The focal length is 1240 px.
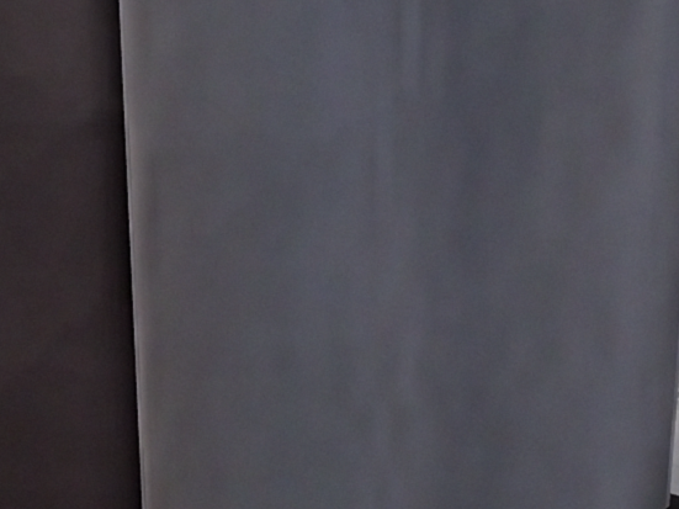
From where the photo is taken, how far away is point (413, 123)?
58 mm

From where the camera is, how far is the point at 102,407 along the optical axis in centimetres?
7.4

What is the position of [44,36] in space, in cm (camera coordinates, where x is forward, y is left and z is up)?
(6.8, 1.6, 1.2)

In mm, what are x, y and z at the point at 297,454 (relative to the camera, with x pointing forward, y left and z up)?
(63, 2, -10)

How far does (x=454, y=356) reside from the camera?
0.06m

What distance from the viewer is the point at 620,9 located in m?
0.06

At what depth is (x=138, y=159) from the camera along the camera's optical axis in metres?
0.06

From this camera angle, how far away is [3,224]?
7.1 centimetres

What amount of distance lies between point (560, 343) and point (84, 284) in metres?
0.03

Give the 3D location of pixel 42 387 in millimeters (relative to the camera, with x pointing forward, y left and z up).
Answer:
(73, 18, -8)

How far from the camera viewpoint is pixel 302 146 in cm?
5.8

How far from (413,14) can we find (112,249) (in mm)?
24

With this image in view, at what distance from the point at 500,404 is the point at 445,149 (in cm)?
1.3

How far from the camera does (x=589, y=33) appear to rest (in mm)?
56

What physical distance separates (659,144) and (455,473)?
0.02 meters

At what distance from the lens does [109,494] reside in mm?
75
